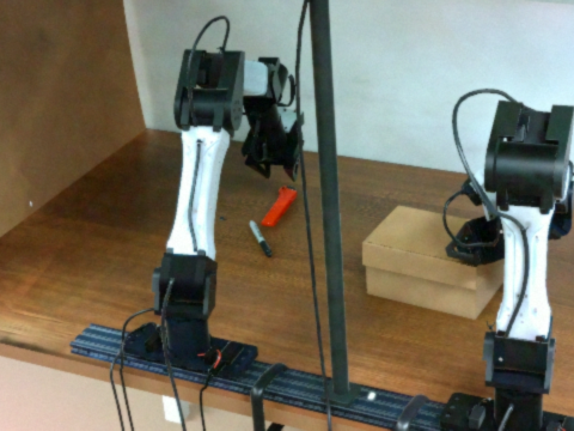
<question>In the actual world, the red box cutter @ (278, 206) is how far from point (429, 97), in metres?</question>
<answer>roughly 0.37 metres</answer>
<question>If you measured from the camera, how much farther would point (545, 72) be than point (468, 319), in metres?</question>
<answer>roughly 0.29 metres</answer>
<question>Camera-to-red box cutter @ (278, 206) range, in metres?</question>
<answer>roughly 2.17 metres</answer>
